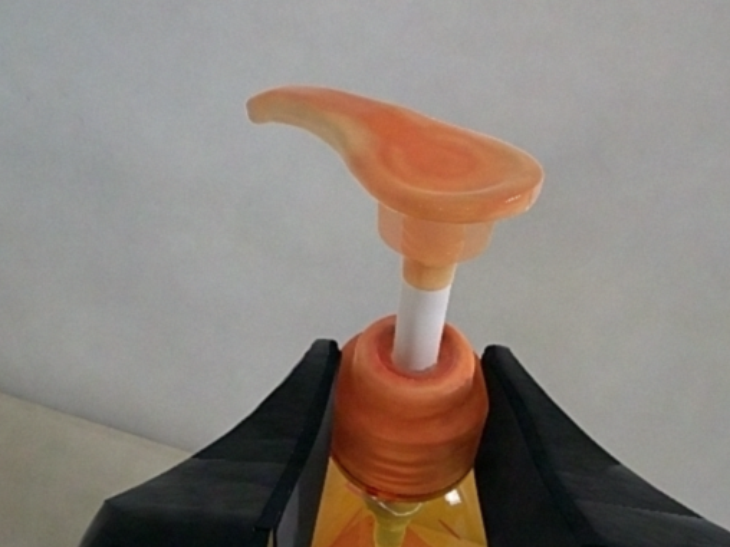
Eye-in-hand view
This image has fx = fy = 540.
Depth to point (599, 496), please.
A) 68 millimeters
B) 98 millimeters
A
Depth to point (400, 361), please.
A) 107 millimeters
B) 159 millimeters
A
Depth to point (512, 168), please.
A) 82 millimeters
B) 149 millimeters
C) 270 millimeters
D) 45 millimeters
A
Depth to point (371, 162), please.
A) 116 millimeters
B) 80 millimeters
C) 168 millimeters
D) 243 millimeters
B
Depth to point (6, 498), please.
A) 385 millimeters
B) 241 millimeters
A
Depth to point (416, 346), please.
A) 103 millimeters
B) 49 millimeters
A
